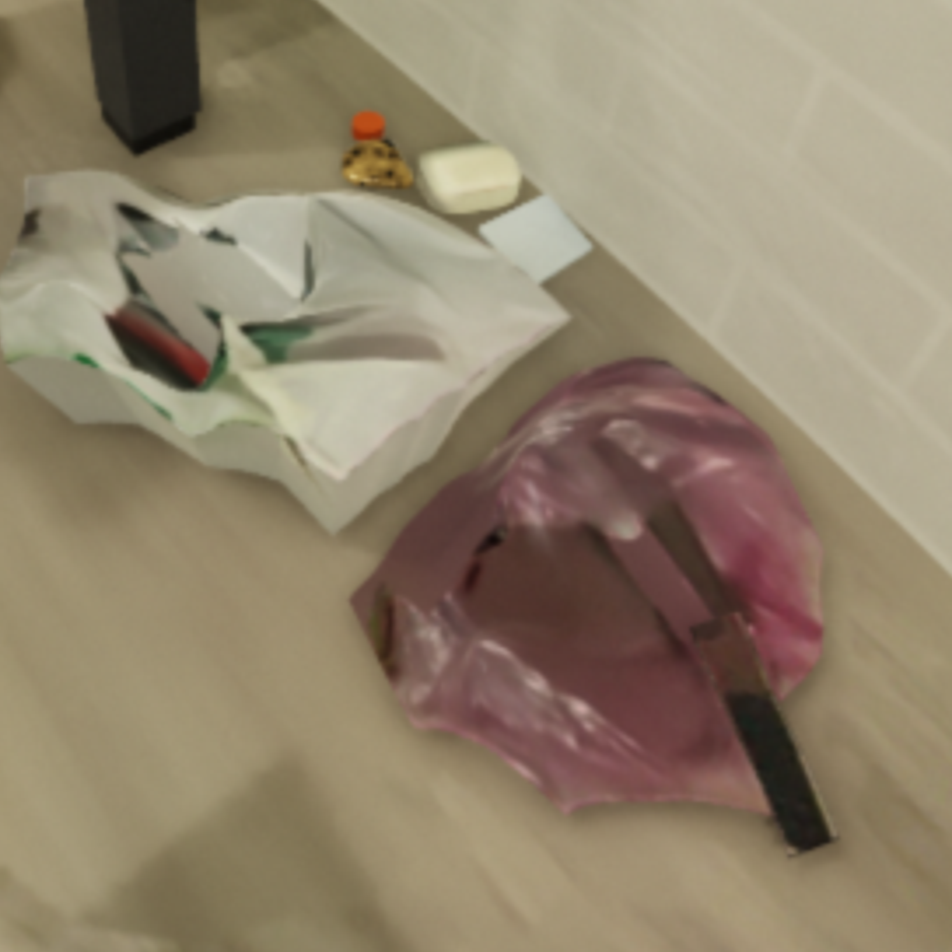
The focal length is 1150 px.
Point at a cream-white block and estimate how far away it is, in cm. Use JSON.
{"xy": [446, 176], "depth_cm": 71.8}
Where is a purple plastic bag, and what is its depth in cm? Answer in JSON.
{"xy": [575, 572], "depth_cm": 55.9}
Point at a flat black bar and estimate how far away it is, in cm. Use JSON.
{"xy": [761, 736], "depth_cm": 52.5}
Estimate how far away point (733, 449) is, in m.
0.616
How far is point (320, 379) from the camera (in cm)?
53.5
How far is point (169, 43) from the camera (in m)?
0.663
